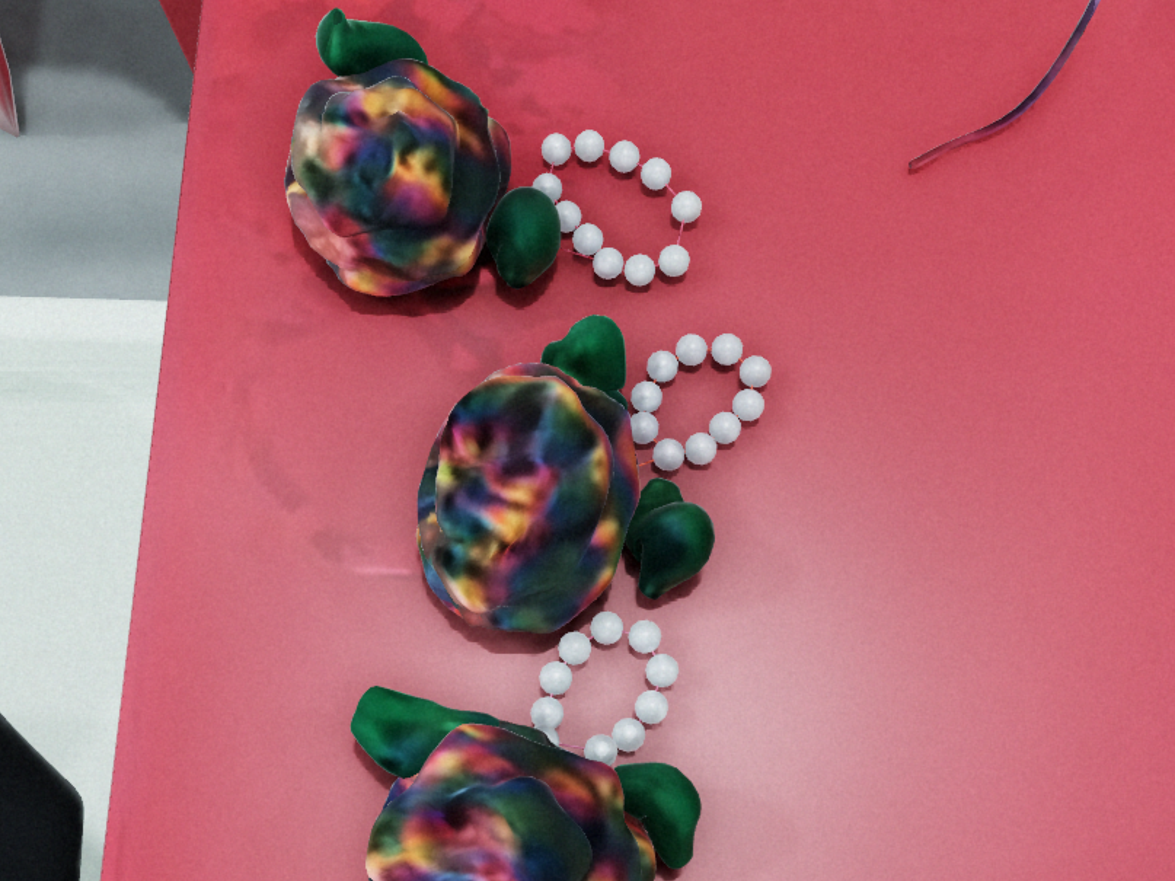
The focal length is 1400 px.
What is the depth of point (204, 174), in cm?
32.2
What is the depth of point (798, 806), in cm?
28.5
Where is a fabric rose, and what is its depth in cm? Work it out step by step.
Pixel: (508, 523)
Endpoints: (567, 623), (610, 319)
Size in pixels = √((610 − 567)² + (623 − 319)²) = 307 px
True size ≈ 6.5 cm
Distance from the camera = focal length × true size / size in pixels = 1400 × 6.5 / 307 = 29.6 cm
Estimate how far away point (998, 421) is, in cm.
30.6
